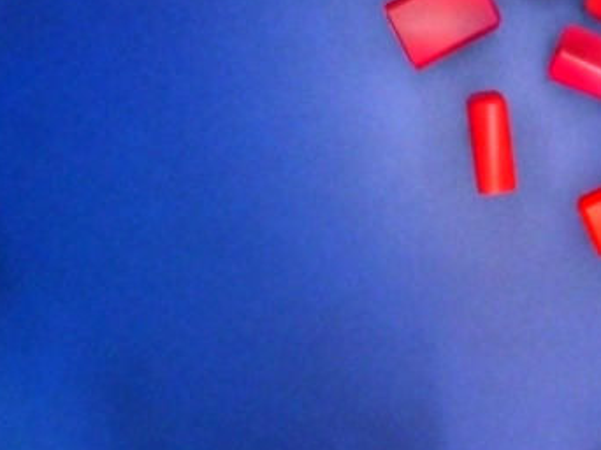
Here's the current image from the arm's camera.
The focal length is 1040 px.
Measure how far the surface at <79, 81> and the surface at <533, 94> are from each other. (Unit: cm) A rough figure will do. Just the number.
5
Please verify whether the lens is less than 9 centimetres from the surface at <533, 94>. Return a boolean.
False
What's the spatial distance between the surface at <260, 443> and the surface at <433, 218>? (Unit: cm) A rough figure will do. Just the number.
4
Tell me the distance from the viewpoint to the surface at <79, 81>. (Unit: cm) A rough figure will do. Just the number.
13
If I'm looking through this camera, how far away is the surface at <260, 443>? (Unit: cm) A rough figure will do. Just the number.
14
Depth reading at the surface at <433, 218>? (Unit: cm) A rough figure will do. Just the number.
13
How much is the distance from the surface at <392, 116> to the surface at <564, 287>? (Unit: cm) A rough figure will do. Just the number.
3
